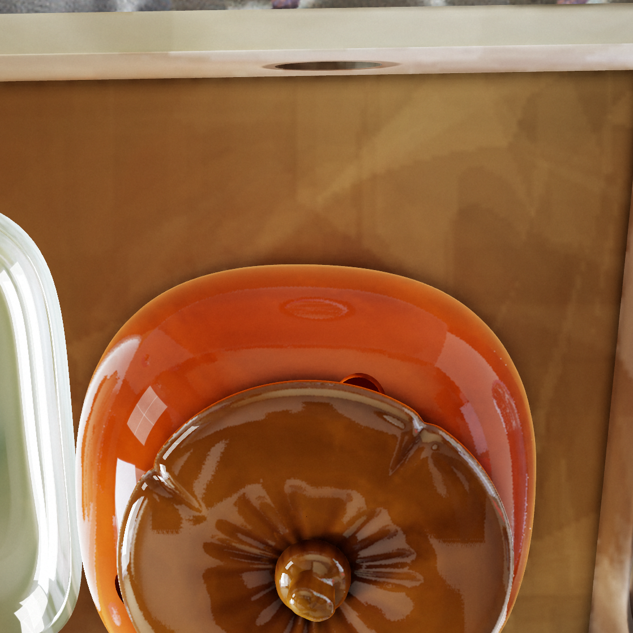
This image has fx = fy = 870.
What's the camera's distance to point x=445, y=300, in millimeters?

About 164 millimeters from the camera.

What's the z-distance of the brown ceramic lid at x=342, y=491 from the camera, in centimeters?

Approximately 13.9 centimeters.

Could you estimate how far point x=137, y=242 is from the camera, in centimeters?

Around 19.1 centimeters.

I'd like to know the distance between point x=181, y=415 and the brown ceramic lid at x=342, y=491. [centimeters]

About 3.0 centimeters.

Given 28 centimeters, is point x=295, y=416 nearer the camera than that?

yes

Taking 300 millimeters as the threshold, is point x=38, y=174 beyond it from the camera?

no

